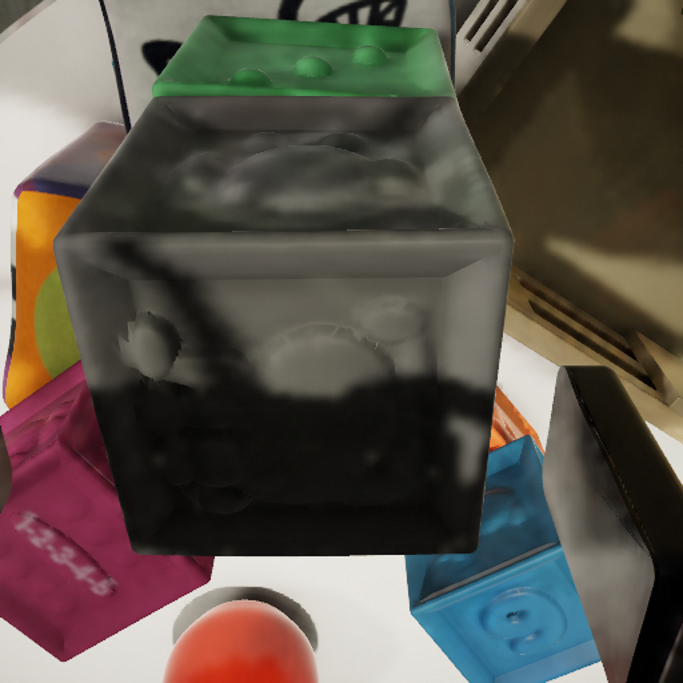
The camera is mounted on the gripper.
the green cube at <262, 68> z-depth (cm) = 15.7
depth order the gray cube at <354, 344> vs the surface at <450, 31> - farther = surface at <450, 31>
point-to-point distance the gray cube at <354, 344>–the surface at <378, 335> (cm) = 0.3
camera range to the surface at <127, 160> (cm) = 11.1
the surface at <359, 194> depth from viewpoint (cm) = 10.6
